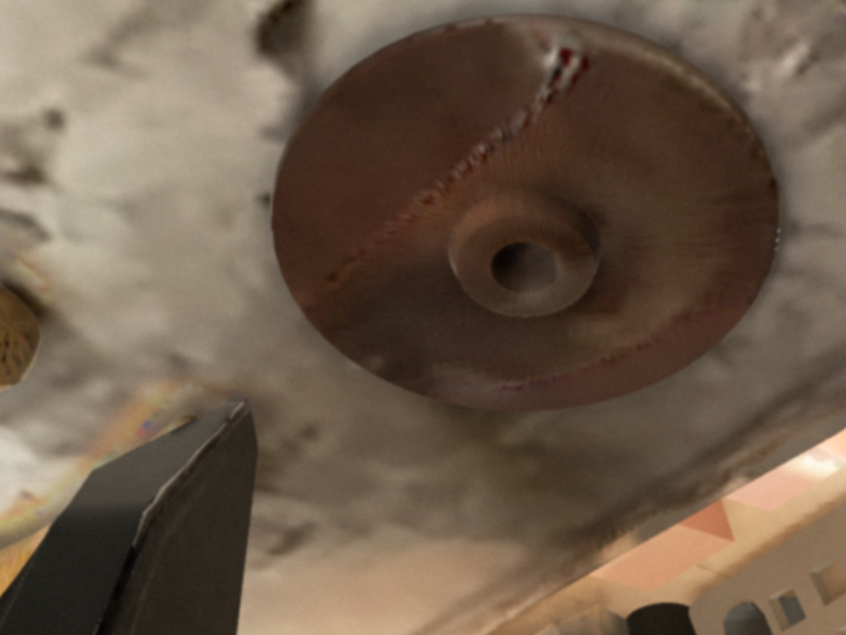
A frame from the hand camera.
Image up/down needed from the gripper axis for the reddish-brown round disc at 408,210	Up
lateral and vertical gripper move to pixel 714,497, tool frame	Right by 27 mm / down by 48 mm
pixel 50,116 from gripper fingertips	65 mm
